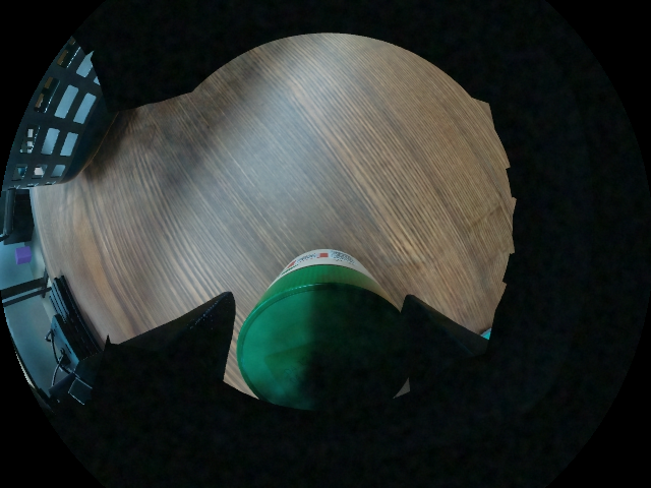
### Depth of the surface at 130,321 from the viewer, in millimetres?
160 millimetres

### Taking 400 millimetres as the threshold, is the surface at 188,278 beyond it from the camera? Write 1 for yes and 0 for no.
0

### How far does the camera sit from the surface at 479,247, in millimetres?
152 millimetres

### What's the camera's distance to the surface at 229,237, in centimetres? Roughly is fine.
15 centimetres

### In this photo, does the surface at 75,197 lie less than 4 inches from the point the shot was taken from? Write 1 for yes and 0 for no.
0

